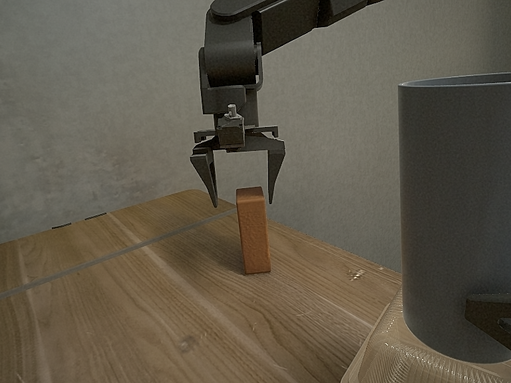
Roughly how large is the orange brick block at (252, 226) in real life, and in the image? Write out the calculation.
Real size ≈ 11.8 cm
Edge pixels: (248, 187), (258, 273)
Size in pixels = √((258 - 248)² + (273 - 187)²) = 87 px
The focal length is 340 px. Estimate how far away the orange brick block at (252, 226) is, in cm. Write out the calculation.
Depth = focal length × real size / size in pixels = 340 × 11.8 / 87 = 46.1 cm
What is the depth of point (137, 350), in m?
0.36
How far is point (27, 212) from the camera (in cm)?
68.4
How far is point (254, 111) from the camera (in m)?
0.42
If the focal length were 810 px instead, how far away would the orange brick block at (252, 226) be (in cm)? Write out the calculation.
Depth = focal length × real size / size in pixels = 810 × 11.8 / 87 = 109.9 cm
